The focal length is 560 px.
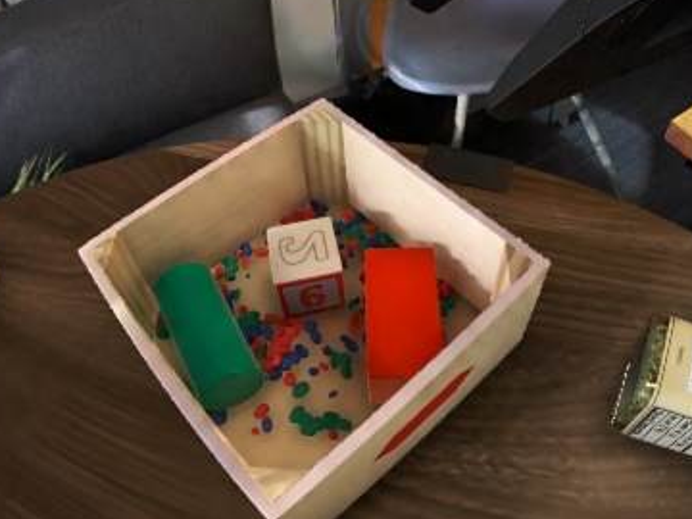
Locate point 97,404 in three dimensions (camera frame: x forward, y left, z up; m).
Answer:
(0.241, 0.116, -0.069)

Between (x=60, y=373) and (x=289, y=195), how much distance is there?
0.480 ft

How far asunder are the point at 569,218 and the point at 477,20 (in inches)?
54.98

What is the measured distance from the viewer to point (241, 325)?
252mm

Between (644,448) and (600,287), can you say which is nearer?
(644,448)

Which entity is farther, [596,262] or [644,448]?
[596,262]

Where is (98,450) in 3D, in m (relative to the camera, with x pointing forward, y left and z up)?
(0.229, 0.112, -0.086)

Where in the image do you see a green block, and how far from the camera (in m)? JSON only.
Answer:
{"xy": [227, 381], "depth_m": 0.214}

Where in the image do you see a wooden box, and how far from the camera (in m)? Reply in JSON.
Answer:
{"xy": [285, 479], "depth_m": 0.160}

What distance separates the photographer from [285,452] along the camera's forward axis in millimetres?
220

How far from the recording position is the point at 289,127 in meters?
0.251

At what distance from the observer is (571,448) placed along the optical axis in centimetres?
21.6

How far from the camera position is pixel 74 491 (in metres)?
0.218

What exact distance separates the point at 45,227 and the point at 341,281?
19.0 cm

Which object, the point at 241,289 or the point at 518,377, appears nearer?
the point at 518,377

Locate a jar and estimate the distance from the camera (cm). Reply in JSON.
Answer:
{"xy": [660, 385], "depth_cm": 18.4}

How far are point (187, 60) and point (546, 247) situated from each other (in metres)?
1.153

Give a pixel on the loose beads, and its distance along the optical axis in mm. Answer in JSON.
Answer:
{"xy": [281, 346], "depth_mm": 245}

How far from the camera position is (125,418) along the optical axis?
237 mm

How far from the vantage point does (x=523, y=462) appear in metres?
0.215

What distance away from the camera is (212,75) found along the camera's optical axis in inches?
51.35
